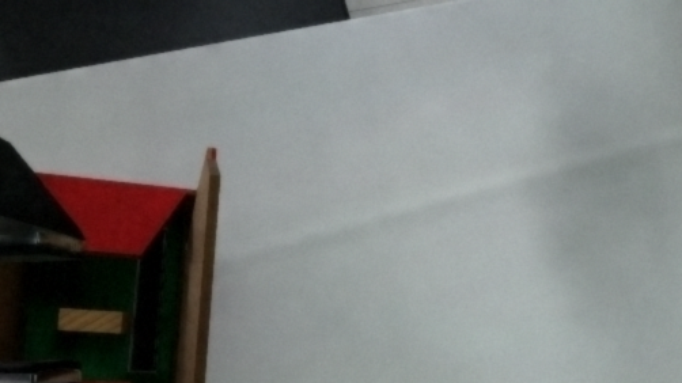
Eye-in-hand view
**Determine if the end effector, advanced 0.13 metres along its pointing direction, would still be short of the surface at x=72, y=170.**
Yes

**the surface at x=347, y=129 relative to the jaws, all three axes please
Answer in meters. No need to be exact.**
Right: 0.06 metres; up: 0.12 metres; forward: 0.26 metres

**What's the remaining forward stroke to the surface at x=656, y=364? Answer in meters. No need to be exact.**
About 0.34 metres

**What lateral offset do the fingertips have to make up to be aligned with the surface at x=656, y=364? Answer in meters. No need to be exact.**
Right: 0.29 metres

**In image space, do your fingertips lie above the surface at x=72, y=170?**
No

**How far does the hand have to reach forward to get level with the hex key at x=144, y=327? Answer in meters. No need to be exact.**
About 0.09 metres

